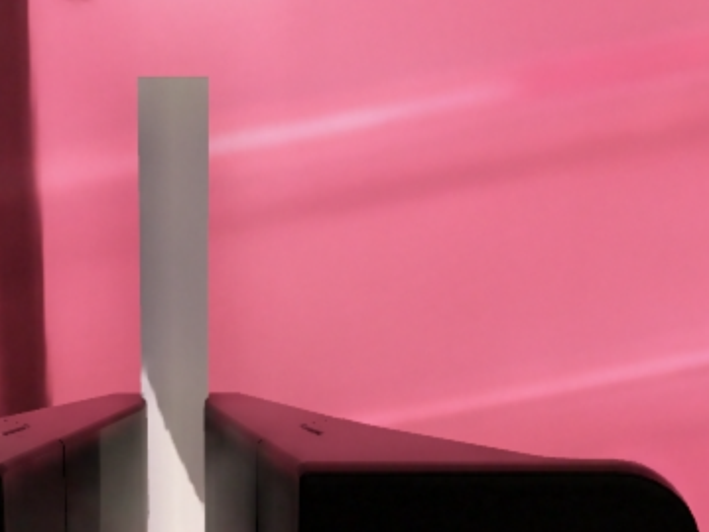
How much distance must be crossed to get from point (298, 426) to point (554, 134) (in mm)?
78

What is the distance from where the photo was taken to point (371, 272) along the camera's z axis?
22.8cm

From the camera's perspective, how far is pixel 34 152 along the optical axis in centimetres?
22.0

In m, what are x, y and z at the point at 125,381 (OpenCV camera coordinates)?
(-0.029, 0.015, 0.230)

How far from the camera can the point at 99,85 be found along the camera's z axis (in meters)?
0.22

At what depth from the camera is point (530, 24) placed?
220mm

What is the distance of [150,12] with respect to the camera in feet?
0.71

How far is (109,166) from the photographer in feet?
0.72

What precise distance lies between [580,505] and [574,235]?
0.333 feet

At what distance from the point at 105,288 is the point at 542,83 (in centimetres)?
5.9

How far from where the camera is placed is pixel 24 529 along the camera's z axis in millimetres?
135

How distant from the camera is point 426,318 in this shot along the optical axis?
0.758 ft

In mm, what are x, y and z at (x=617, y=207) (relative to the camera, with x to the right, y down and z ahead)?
(32, -7, 228)

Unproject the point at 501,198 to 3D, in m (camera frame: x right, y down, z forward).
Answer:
(0.018, -0.008, 0.227)

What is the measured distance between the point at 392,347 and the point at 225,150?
33 millimetres

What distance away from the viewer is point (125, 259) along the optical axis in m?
0.23
